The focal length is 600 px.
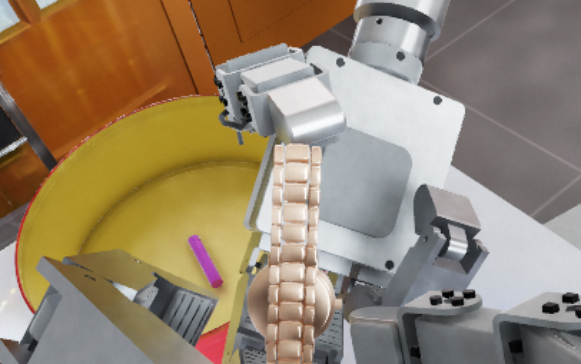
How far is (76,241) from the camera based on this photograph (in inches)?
23.59

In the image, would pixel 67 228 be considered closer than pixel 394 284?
No

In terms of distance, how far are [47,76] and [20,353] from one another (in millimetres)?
1581

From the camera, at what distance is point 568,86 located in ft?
5.524

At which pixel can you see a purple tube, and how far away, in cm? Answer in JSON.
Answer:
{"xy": [211, 277], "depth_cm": 52.9}

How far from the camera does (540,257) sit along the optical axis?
0.499 m

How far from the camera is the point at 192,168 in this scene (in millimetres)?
648

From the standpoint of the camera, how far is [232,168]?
0.634 metres

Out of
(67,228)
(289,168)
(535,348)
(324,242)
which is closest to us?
(535,348)

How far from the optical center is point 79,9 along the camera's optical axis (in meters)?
1.527

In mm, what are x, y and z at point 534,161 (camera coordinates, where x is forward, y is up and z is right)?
(1536, 51, 608)

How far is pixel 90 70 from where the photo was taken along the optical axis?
5.357ft

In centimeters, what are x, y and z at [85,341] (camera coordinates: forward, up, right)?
(11.5, -3.1, -4.0)

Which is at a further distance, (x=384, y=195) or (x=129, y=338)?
(x=384, y=195)

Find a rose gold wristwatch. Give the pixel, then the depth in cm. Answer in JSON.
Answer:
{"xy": [299, 294], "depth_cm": 20.7}

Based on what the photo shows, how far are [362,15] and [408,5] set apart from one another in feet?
0.119

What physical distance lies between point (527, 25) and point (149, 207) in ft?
5.311

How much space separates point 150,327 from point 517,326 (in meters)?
0.101

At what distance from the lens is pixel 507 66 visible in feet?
5.859
